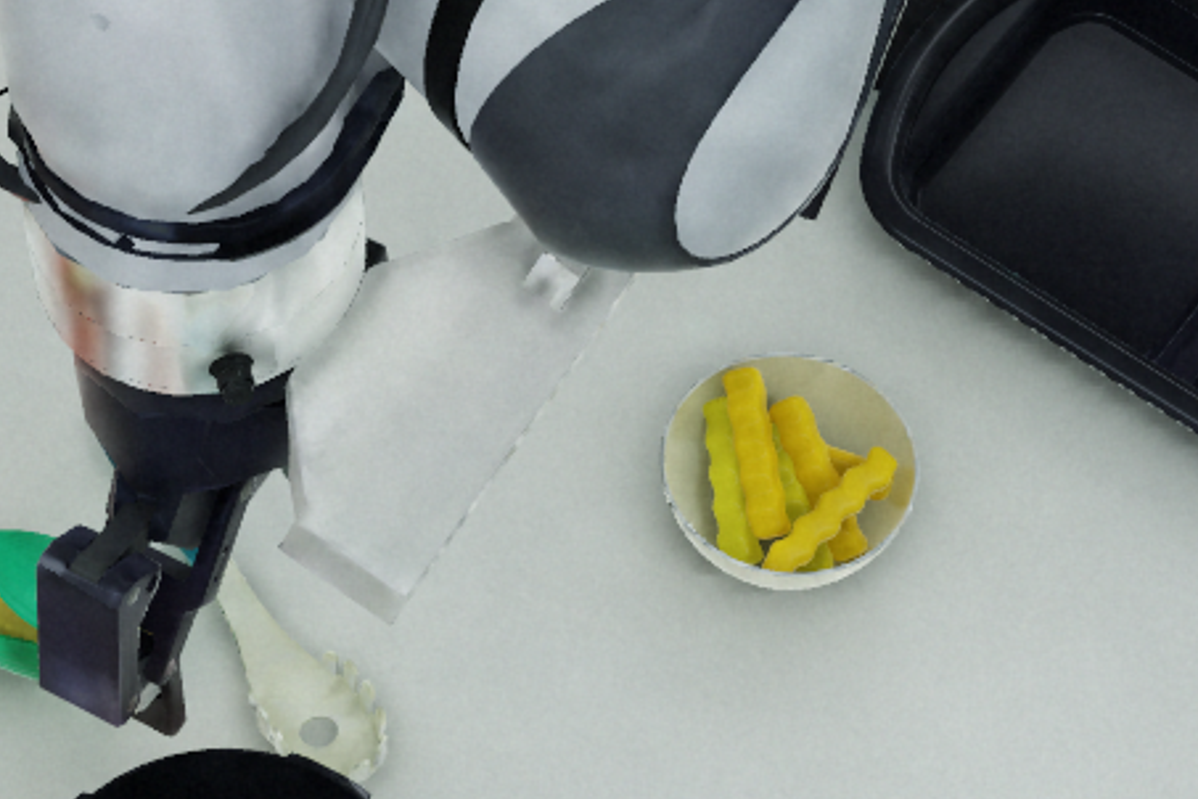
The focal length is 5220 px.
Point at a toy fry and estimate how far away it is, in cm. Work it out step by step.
Location: (765, 456)
Edge pixels: (740, 368), (771, 536)
Size in pixels = sqrt((771 - 740)^2 + (536 - 368)^2) = 171 px
True size: about 5.5 cm
Distance = focal length * true size / size in pixels = 5220 * 5.5 / 171 = 167.9 cm
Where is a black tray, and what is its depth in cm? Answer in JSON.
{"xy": [1024, 149], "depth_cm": 176.5}
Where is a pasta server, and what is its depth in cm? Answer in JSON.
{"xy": [279, 694], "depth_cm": 164.5}
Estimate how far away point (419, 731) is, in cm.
164.5
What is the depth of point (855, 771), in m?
1.65
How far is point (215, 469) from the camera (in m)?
1.40
